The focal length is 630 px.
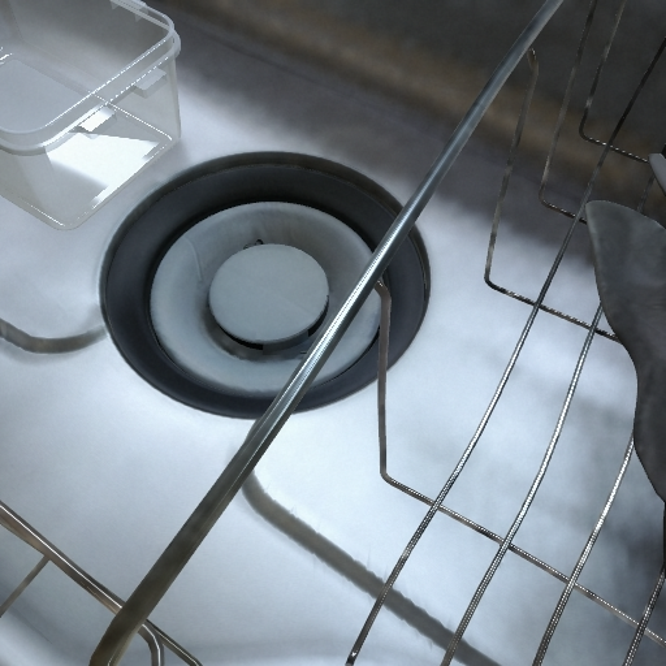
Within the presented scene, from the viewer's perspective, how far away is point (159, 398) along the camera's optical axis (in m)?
0.33

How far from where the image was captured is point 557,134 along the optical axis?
10.77 inches

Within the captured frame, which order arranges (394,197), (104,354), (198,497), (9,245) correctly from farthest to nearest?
(394,197) > (9,245) > (104,354) > (198,497)

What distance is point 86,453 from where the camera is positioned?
1.004 feet

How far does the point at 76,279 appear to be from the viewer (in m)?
0.36

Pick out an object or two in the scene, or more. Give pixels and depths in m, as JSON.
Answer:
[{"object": "small wire rack", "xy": [39, 540], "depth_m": 0.143}]

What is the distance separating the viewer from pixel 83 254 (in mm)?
370

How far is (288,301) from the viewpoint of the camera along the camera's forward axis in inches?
15.05

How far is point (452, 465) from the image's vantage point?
1.011 feet

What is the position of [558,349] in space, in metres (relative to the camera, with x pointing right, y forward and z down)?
(0.123, 0.345, 0.009)

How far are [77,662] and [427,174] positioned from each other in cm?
23.4

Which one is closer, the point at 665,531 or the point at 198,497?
the point at 665,531

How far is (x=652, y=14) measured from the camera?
1.107 feet

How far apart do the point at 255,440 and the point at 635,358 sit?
0.15m

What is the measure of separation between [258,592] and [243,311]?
16.5 cm

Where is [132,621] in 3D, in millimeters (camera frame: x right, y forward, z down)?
(-31, 97, 44)

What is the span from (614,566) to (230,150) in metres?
0.33
